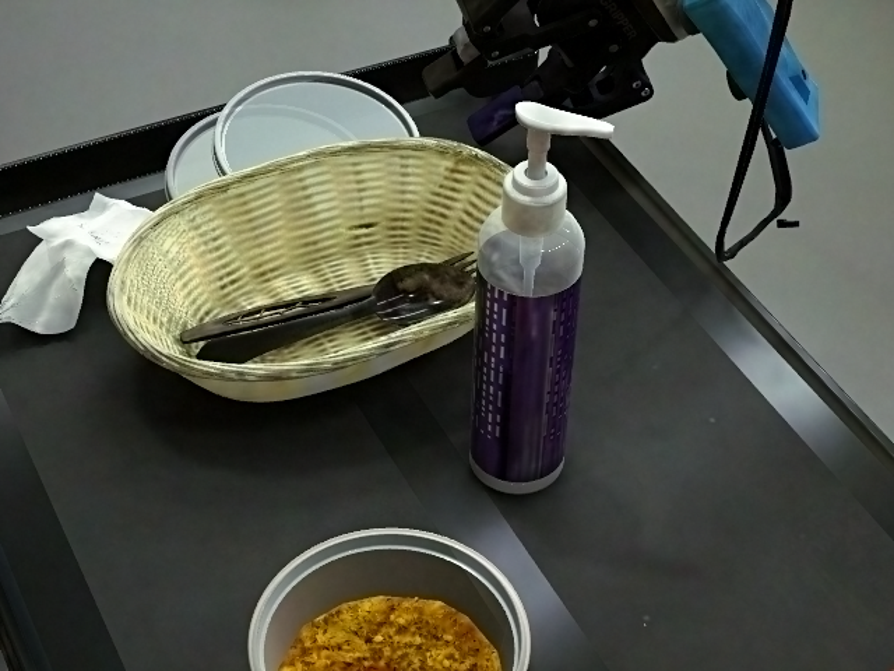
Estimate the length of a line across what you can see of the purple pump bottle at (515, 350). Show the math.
Real size: about 4.6 cm
Opposite edges: (473, 348), (574, 354)
Size in the image = sqrt((574 - 473)^2 + (354 - 348)^2) = 101 px
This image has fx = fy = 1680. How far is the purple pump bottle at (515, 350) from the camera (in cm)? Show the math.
Depth = focal length * real size / size in the image = 1680 * 4.6 / 101 = 76.5 cm
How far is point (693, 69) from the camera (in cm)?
251.4
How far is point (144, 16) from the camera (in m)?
2.595
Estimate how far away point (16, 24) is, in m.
2.572
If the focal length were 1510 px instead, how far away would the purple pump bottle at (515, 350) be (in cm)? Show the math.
Depth = focal length * real size / size in the image = 1510 * 4.6 / 101 = 68.8 cm
